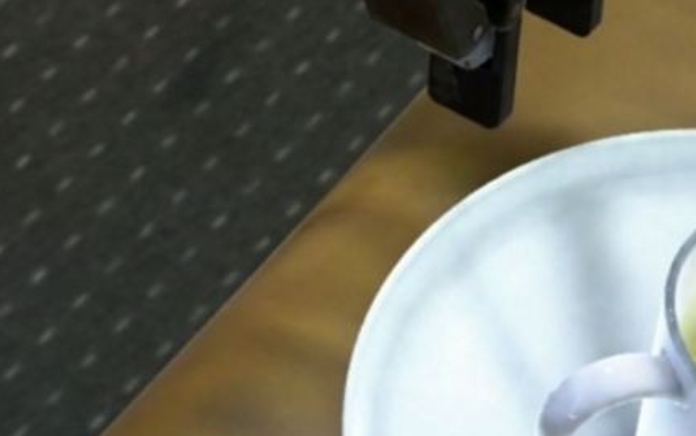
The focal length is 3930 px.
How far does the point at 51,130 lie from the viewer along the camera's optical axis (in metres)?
1.969

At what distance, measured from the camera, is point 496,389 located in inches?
49.43

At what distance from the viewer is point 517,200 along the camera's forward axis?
50.98 inches

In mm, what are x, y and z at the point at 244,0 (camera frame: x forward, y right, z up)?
(2035, -53, 112)

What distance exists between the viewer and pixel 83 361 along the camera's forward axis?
73.85 inches

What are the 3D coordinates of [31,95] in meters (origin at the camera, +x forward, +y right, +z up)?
(1.984, -0.160, 0.062)

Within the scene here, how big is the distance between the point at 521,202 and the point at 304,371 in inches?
3.64

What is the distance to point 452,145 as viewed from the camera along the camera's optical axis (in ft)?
4.429

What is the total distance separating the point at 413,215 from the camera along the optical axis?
1325 mm

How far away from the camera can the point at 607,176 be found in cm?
130.9

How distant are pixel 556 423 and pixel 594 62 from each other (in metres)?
0.252

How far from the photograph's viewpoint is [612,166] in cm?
130.8

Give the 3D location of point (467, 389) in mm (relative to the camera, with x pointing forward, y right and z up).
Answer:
(1254, 38, -55)

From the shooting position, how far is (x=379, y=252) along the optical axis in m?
1.313
